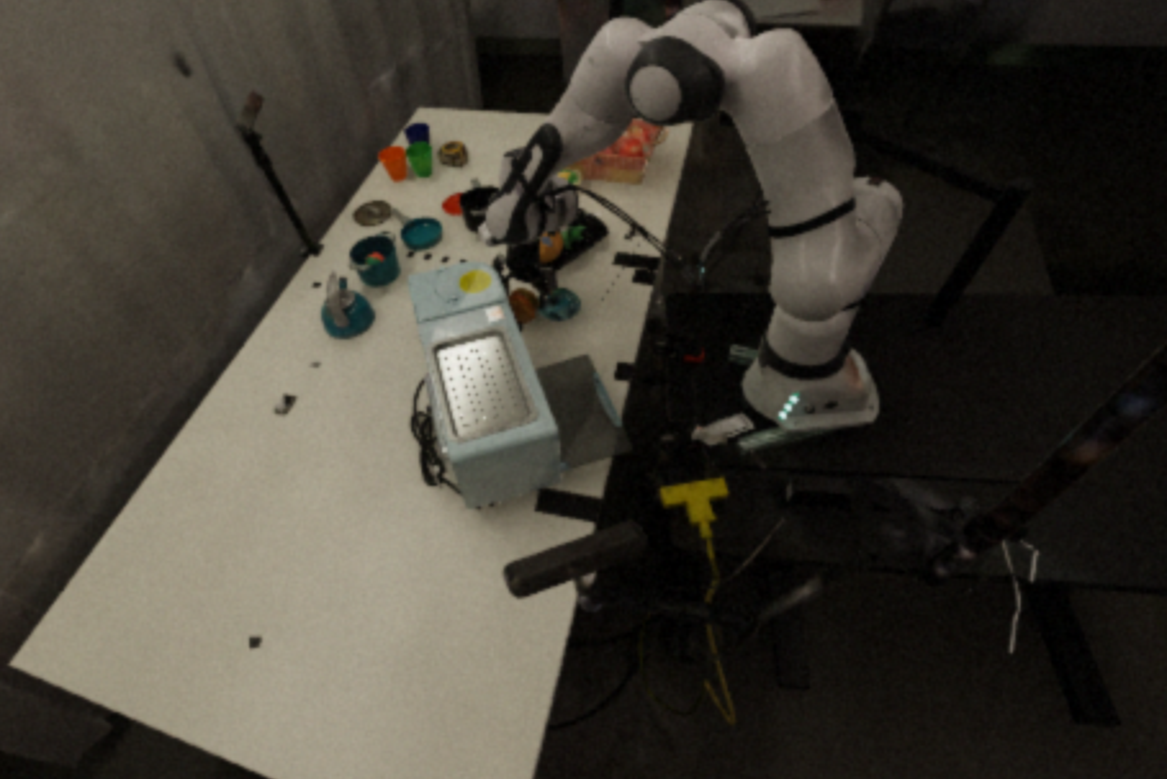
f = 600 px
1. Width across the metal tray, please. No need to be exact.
15 centimeters or so.
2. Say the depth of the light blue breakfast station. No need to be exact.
The depth is 117 centimeters.
